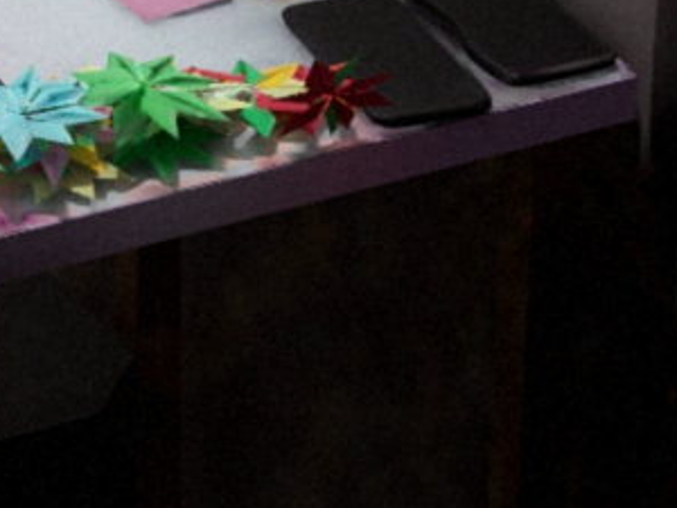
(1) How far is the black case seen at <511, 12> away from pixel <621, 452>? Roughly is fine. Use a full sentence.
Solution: Measured in 3D, the distance from the black case seen at <511, 12> to pixel <621, 452> is 0.3 meters.
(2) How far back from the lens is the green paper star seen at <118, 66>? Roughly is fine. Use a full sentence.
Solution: From where the picture was taken, the green paper star seen at <118, 66> is about 3.1 meters away.
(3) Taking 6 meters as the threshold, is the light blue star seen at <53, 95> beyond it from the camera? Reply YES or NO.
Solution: NO
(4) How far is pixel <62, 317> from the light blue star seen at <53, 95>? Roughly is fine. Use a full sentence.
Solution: Taking depth into account, pixel <62, 317> and the light blue star seen at <53, 95> are 0.8 meters apart.
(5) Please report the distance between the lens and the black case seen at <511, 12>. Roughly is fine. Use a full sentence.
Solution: The distance between the lens and the black case seen at <511, 12> is 3.2 meters.
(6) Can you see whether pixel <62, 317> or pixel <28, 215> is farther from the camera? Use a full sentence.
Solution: As for pixel <62, 317> and pixel <28, 215>, the farther away is pixel <62, 317>.
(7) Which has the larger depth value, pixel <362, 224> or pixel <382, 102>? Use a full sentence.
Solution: In terms of distance to the camera, between pixel <362, 224> and pixel <382, 102> the larger belongs to pixel <362, 224>.
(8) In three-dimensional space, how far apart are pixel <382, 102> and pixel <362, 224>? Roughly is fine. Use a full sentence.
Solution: A straight line from pixel <382, 102> to pixel <362, 224> would be 0.5 meters long.
